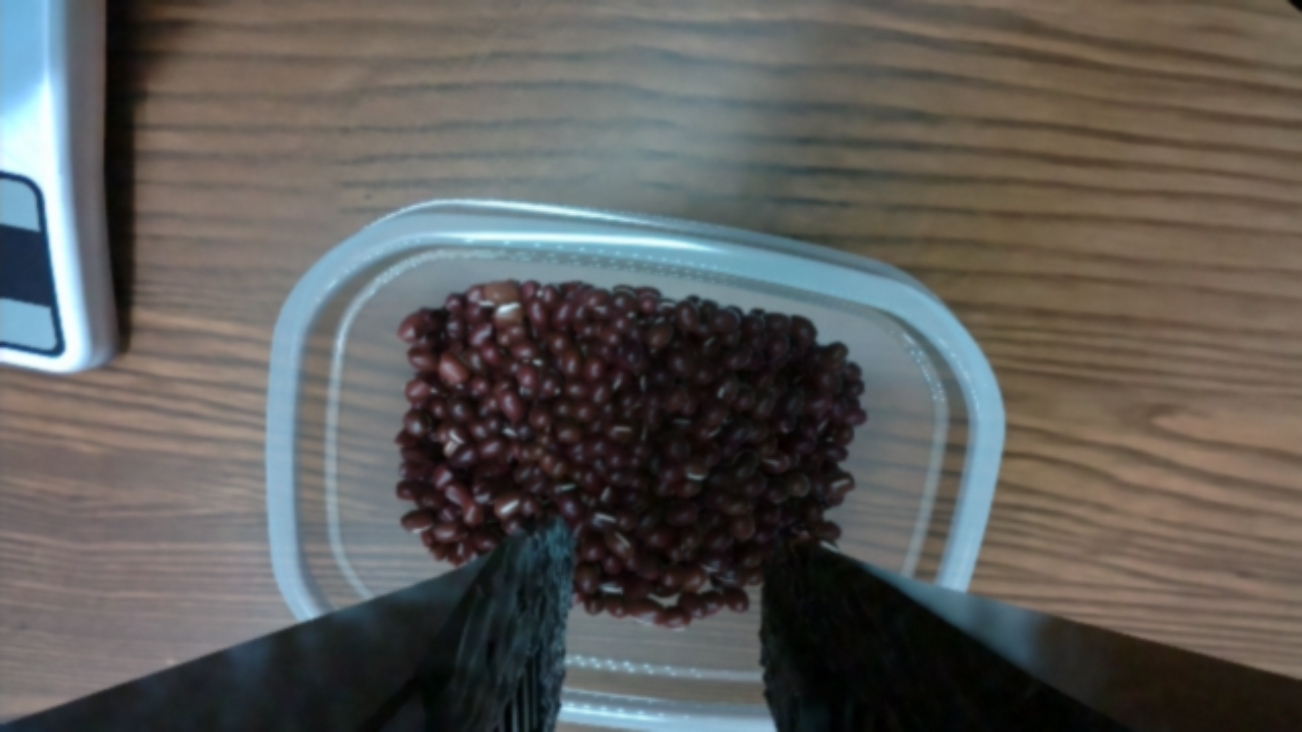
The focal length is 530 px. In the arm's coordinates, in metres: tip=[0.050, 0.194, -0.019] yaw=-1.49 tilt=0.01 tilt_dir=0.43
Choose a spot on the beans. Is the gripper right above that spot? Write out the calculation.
Beans: pixel (580, 310)
Where the gripper would land: (661, 457)
Gap right in the picture ~ -0.021 m
Gap up in the picture ~ 0.042 m
Picture right, in the arm's axes = (cos(yaw), sin(yaw)) = (cos(-1.49), sin(-1.49)) = (0.081, -0.997)
Picture up, in the arm's axes = (-sin(yaw), cos(yaw)) = (0.997, 0.081)
Move = gap right * picture right + gap up * picture up = -0.021 * (0.081, -0.997) + 0.042 * (0.997, 0.081) = (0.040, 0.024) m
New position = tip + move = (0.050, 0.194) + (0.040, 0.024) = (0.090, 0.218) m
Distance to move = sqrt(0.040**2 + 0.024**2) = 0.047 m
Lined up (within 0.02 m)? 0.047 >= 0.02, so no
